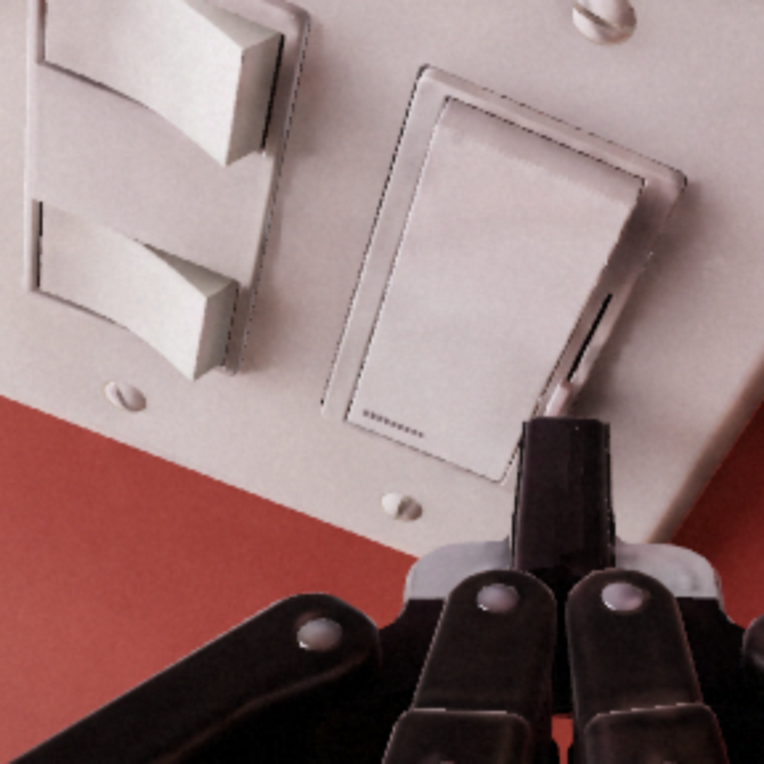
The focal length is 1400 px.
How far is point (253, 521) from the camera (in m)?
0.244
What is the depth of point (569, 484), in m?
0.170
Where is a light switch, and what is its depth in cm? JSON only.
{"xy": [176, 43], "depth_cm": 16.2}
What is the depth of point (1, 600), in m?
0.284
